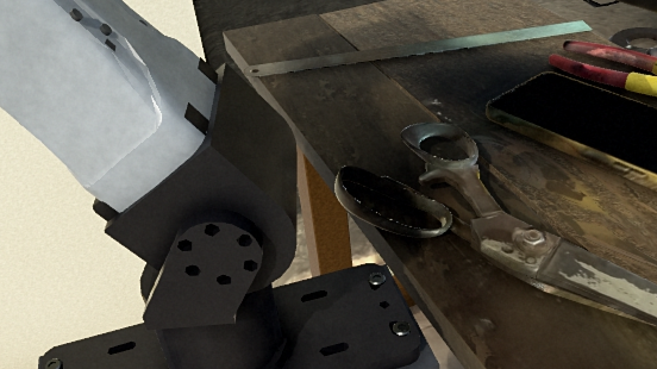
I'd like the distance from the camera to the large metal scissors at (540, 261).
0.394 m
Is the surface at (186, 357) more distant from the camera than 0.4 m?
No
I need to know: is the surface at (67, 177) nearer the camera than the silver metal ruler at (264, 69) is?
No
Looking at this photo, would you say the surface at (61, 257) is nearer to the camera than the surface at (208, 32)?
Yes
